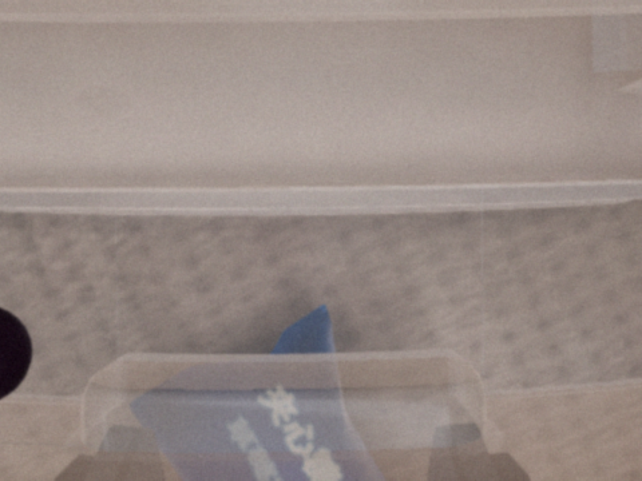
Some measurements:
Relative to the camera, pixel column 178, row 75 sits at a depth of 6.5 cm.
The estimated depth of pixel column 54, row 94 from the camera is 6.4 cm.
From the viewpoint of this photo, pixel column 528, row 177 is 6.6 cm away.
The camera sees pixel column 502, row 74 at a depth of 6.5 cm.
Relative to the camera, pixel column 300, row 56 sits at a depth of 6.5 cm.
